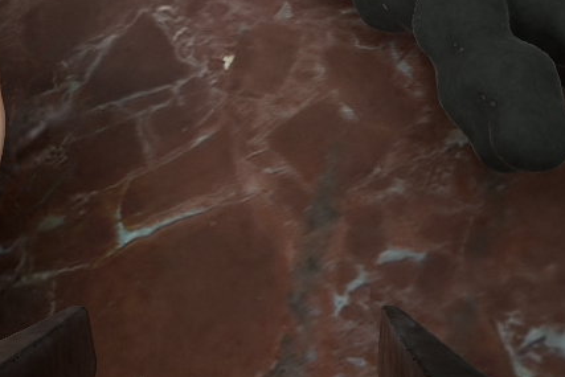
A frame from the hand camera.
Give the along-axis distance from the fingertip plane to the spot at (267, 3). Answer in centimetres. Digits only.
15.5
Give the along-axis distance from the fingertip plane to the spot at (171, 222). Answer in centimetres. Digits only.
9.2
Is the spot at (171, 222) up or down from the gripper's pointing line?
down
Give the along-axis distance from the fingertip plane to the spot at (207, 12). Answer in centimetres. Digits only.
15.8
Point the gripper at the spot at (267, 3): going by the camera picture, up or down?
up
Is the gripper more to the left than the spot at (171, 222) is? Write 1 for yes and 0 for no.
0
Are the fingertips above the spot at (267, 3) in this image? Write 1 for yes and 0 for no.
0
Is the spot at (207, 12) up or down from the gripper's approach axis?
up
